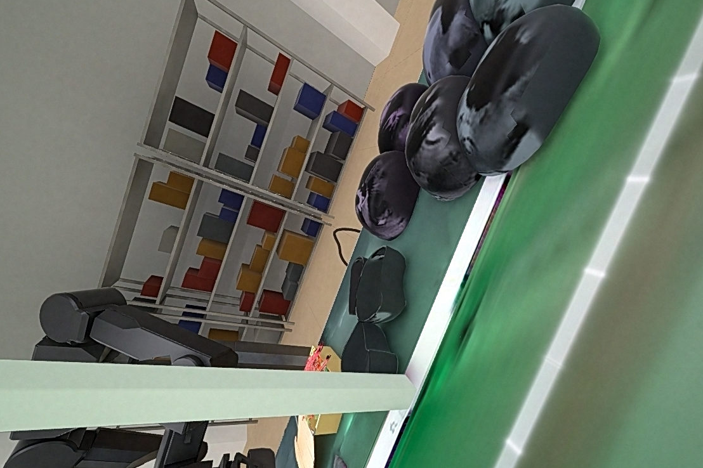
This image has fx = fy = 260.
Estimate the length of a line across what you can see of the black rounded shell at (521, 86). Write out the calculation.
Physical span ~ 14.5 cm
Endpoints: (479, 61), (562, 111)
Span in the image = sqrt((562 - 479)**2 + (111 - 61)**2) = 97 px
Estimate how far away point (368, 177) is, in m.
0.593
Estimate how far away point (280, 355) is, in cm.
104.7
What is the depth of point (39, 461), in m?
0.673
